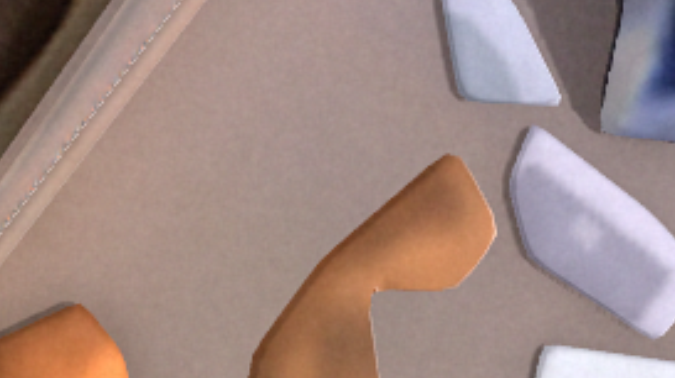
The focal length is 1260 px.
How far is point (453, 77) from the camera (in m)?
0.222
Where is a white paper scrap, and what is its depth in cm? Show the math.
Pixel: (508, 45)
Edges: (452, 59), (524, 23)
Size in the image = sqrt((524 - 452)**2 + (59 - 23)**2) = 80 px
True size ~ 1.4 cm
Depth = focal length * true size / size in the image = 1260 * 1.4 / 80 = 22.1 cm
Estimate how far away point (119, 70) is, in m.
0.169
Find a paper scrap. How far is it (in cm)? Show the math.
Pixel: (646, 268)
Edges: (560, 279), (627, 192)
Size in the image = sqrt((627 - 560)**2 + (279 - 192)**2) = 110 px
True size ~ 1.9 cm
Depth = focal length * true size / size in the image = 1260 * 1.9 / 110 = 21.8 cm
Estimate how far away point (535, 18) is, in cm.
22.0
